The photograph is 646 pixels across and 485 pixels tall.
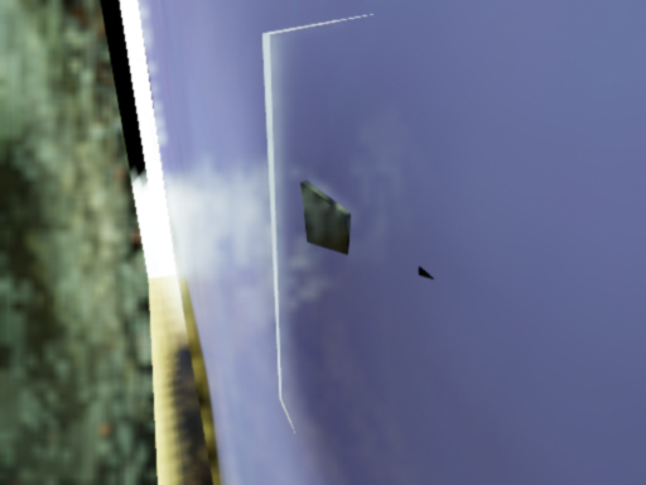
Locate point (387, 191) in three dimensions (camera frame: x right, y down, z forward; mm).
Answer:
(10, -8, 63)

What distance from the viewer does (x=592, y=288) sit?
0.113 ft

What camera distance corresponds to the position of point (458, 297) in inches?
2.00

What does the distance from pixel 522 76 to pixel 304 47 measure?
6.0cm

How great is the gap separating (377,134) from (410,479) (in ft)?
0.19

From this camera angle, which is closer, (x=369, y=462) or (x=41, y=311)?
(x=369, y=462)

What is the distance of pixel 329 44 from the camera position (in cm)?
7.5

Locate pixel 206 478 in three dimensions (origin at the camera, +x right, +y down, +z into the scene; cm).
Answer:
(-38.3, 77.2, 134.8)

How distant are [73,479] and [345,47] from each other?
565 millimetres

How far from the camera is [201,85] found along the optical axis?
9.95 inches

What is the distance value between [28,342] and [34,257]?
10.1 cm

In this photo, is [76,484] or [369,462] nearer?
[369,462]

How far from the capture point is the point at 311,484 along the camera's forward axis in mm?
134

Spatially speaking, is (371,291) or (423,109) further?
(371,291)

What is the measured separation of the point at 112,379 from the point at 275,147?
83.6cm

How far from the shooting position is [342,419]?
0.317 feet

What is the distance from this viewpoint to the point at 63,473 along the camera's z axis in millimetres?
428

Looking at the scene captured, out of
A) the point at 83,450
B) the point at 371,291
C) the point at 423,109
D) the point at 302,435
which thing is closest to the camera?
the point at 423,109

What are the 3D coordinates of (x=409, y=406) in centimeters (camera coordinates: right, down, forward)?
(1.4, 2.6, 6.6)

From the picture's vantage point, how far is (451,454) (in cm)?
5.7

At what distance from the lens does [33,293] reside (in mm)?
417

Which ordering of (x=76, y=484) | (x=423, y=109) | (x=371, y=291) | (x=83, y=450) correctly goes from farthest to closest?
(x=83, y=450)
(x=76, y=484)
(x=371, y=291)
(x=423, y=109)

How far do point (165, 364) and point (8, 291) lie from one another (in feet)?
5.35
